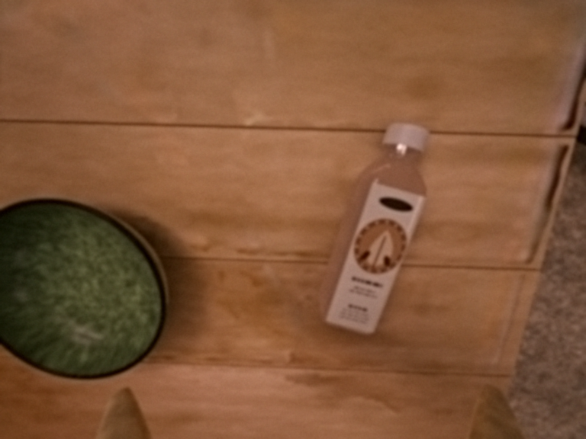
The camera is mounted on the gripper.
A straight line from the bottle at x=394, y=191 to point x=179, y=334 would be 30.8 centimetres long.
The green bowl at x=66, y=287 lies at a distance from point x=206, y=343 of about 18.1 centimetres.
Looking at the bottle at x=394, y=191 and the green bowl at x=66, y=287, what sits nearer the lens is the bottle.
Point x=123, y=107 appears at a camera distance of 23.7 centimetres.
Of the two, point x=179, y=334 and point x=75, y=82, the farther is point x=179, y=334.
